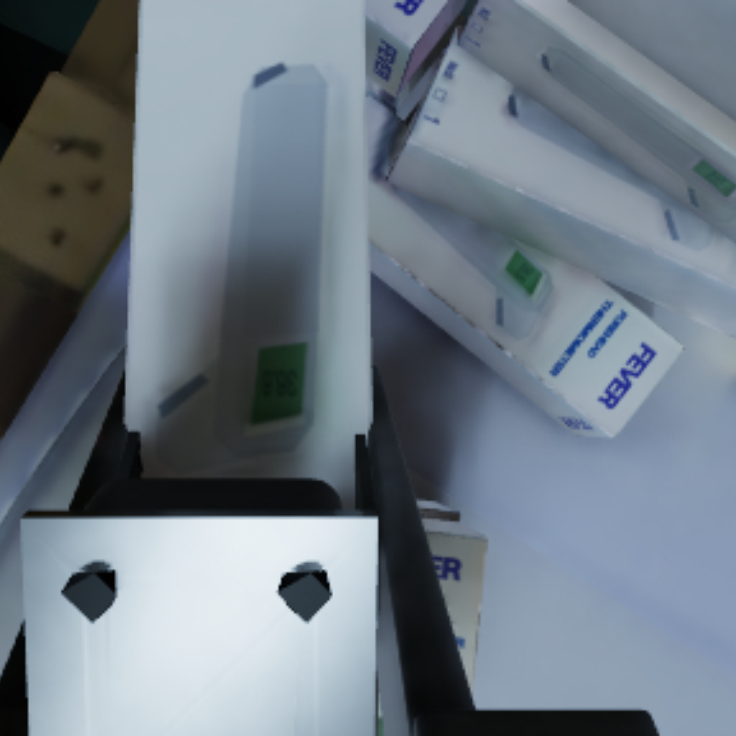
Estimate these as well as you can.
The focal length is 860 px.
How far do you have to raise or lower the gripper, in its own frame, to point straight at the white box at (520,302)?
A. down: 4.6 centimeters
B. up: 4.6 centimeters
A
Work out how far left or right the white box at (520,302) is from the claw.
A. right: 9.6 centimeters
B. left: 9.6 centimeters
A
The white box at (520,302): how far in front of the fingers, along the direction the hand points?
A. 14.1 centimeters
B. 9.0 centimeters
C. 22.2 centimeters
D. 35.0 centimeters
A
